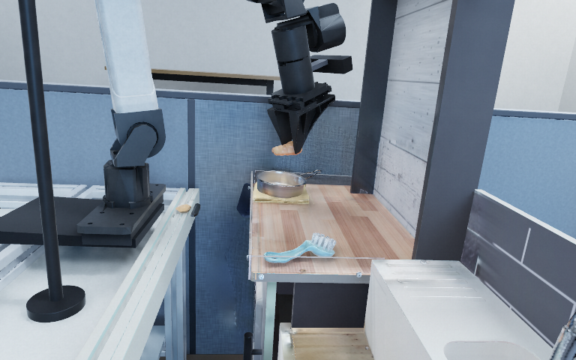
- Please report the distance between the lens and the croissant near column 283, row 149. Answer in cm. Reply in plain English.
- About 68.6cm.
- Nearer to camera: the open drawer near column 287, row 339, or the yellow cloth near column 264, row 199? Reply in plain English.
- The open drawer, by the look of it.
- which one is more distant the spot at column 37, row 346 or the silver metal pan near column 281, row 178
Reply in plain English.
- The silver metal pan near column 281, row 178 lies farther out.
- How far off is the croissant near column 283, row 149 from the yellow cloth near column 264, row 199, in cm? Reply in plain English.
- Roughly 9.6cm in a straight line.
